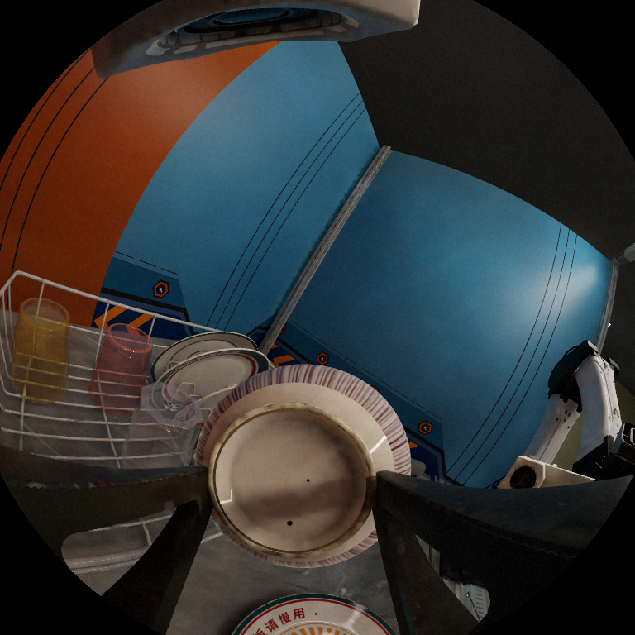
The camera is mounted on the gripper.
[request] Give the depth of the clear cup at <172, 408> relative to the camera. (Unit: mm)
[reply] Around 179mm.
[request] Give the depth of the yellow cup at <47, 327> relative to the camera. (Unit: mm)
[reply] Around 127mm.
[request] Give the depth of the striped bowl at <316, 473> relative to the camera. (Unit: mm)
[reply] Around 65mm.
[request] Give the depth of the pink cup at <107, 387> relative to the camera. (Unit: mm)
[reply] Around 191mm.
